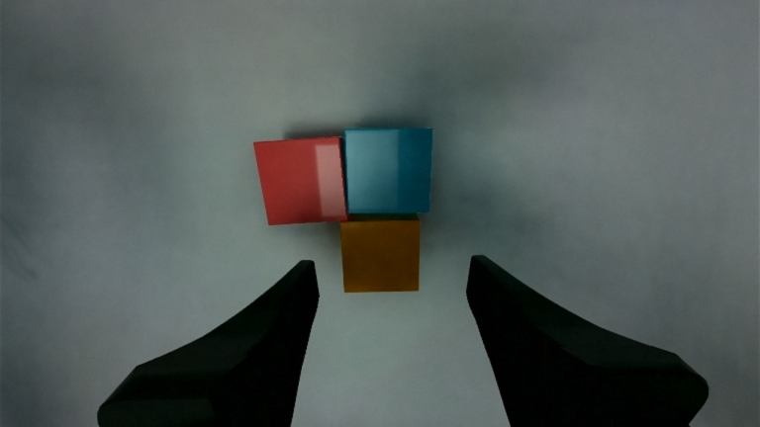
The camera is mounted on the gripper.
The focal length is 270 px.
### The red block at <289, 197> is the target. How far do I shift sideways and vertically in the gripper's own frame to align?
Move 4.9 centimeters left and 2.9 centimeters up.

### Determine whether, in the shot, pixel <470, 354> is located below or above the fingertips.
Pixel <470, 354> appears below the fingertips in the shot.

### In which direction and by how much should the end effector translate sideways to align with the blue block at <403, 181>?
That's 0.5 centimeters right.

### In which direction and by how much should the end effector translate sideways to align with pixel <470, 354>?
That's 6.3 centimeters right.

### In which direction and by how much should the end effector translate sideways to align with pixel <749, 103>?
That's 21.0 centimeters right.

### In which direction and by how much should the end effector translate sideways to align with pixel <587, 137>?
That's 11.9 centimeters right.

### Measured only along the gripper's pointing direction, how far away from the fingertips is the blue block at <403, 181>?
About 2.2 centimeters.

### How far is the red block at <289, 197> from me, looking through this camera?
Its depth is about 13.1 centimeters.

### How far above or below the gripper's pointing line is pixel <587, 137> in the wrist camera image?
Just 5.0 centimeters up.

